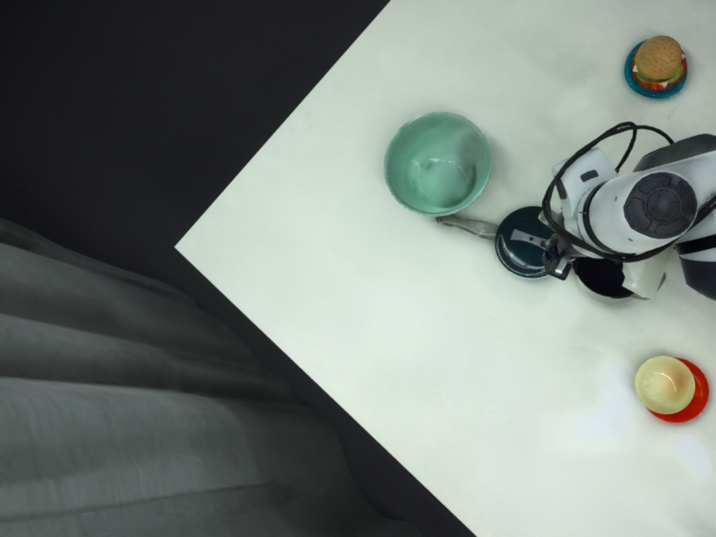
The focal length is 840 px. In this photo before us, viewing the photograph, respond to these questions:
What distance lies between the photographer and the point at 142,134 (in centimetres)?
241.4

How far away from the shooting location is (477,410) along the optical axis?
129.4 cm

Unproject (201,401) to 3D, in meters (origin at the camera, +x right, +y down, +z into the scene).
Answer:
(-0.265, 0.223, 1.421)

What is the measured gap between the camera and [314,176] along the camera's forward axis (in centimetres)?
143.0

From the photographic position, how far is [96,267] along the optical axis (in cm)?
180.1

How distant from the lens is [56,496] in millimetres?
903

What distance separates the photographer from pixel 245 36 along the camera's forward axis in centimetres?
239.6

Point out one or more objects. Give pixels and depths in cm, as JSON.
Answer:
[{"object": "mint green bowl", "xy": [428, 175], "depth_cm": 138.0}, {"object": "small cream bowl", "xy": [670, 396], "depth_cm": 122.3}]

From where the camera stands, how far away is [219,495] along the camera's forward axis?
130.6cm

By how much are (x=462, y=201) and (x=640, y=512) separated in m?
0.53

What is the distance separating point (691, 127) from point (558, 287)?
12.64 inches

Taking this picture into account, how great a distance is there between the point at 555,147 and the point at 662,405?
43.0 centimetres

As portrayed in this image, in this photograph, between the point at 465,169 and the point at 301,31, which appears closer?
the point at 465,169

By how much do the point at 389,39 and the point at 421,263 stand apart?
398 mm

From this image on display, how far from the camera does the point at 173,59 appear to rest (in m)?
2.44

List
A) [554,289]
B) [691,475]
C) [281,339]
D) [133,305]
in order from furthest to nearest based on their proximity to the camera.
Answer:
[133,305]
[281,339]
[554,289]
[691,475]

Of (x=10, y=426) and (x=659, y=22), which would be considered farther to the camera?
(x=659, y=22)

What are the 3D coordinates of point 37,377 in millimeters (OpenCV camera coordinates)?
(-425, 145, 1116)
